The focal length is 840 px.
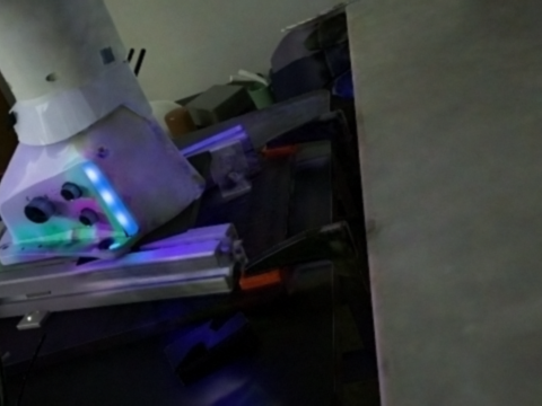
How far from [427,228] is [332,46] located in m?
1.213

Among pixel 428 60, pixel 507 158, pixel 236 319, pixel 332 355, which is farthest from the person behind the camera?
pixel 428 60

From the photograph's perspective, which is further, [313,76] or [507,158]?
[313,76]

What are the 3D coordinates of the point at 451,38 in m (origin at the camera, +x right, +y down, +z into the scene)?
(0.214, -0.195, 1.008)

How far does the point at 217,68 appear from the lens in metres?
2.248

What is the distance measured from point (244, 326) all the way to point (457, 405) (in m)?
0.210

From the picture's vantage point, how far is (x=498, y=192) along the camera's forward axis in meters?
0.675

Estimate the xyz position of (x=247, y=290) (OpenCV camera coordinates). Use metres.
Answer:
(-0.019, 0.073, 0.702)

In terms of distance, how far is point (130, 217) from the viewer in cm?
75.3

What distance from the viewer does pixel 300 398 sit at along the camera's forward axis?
0.580 metres

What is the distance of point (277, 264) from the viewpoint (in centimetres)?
70.1

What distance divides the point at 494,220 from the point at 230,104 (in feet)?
4.479

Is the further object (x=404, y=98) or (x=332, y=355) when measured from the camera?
(x=404, y=98)

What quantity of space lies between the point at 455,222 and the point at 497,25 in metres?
0.416

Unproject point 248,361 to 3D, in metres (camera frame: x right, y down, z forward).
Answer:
(-0.017, 0.120, 0.639)

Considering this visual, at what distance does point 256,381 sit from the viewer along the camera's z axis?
614 mm

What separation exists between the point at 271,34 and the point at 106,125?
1509 millimetres

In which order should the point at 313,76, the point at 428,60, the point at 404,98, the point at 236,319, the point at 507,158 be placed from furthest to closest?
the point at 313,76, the point at 428,60, the point at 404,98, the point at 507,158, the point at 236,319

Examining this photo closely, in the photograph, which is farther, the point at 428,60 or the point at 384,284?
the point at 428,60

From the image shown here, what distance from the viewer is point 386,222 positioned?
0.698 meters

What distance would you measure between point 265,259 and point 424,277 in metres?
0.144

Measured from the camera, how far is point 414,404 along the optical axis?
1.658 feet

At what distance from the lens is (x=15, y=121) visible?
777 millimetres
